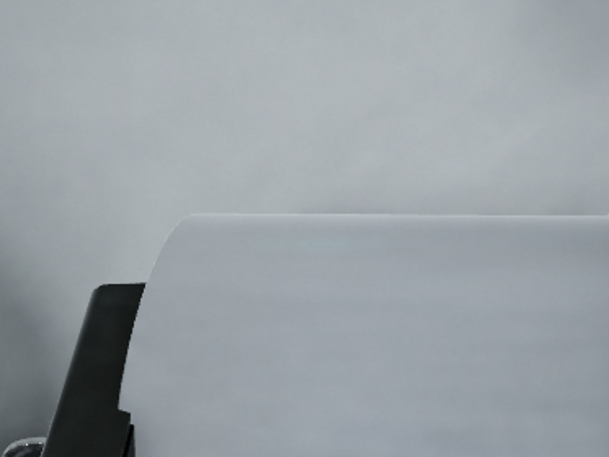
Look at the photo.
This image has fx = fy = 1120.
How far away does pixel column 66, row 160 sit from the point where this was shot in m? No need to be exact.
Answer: Approx. 0.17 m
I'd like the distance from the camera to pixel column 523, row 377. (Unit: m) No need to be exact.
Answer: Approx. 0.08 m
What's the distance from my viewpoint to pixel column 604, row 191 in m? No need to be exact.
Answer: Approx. 0.17 m
